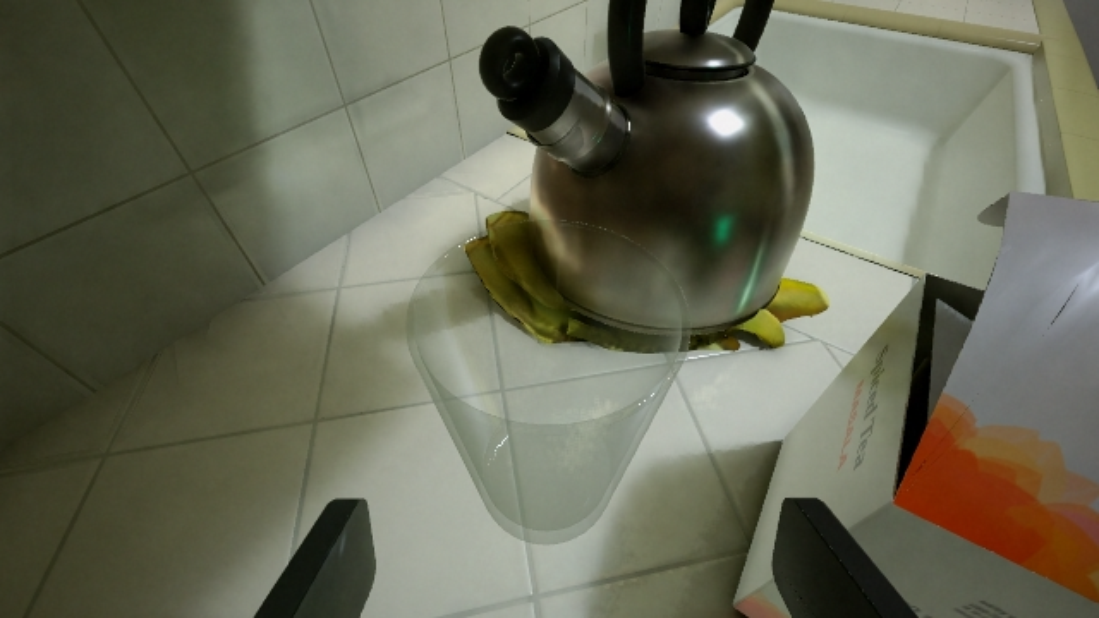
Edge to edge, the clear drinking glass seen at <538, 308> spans 8.0 centimetres.
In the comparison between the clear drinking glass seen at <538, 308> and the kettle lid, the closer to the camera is the clear drinking glass.
